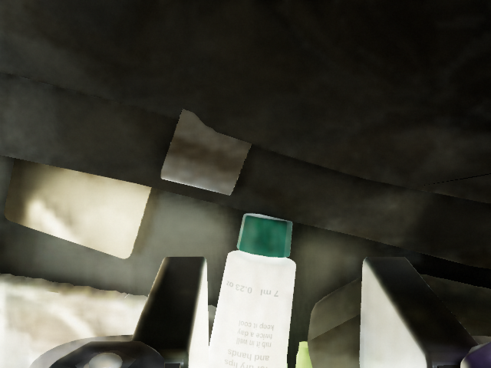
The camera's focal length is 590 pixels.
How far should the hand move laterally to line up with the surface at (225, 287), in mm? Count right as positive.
-11

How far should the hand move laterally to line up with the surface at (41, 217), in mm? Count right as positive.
-56

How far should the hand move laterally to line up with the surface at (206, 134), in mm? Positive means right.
-15

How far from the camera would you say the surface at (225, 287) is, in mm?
128

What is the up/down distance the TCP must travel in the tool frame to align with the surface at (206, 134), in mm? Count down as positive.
-29

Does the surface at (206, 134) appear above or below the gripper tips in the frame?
above

